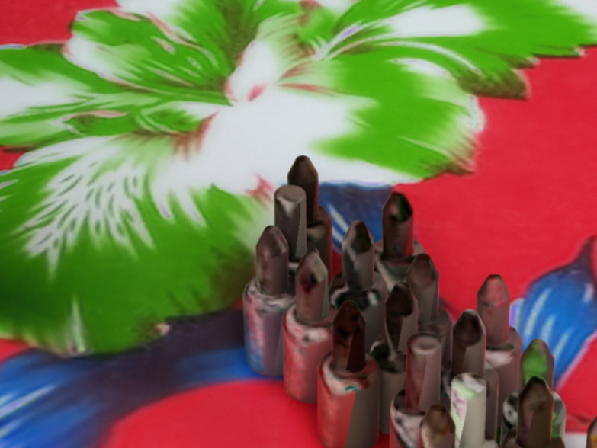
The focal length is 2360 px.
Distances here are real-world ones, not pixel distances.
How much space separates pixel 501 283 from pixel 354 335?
2.8 centimetres

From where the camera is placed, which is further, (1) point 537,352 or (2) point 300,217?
(2) point 300,217

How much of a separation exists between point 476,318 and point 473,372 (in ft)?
0.04

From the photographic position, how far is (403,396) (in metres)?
0.41

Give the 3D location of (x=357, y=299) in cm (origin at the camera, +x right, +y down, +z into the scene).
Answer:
(1.1, 1.4, 43.7)

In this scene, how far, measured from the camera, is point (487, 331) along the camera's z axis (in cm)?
42.3

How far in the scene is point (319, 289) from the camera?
16.80 inches

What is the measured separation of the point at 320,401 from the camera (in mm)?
424

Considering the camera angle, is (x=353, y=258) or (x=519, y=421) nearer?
(x=519, y=421)

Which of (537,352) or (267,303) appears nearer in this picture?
(537,352)

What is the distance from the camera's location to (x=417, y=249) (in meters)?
0.45

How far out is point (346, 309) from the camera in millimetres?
413

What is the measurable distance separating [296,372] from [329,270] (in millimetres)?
34

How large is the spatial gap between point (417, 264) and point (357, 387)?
25mm

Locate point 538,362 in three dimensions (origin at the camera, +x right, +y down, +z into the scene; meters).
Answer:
(0.041, 0.024, 0.404)

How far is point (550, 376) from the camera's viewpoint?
0.41m

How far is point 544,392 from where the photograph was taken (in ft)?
1.30

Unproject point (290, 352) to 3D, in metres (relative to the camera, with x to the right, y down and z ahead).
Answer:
(-0.001, 0.024, 0.434)

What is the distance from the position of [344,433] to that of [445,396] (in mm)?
22

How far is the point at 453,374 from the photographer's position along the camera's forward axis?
418 millimetres
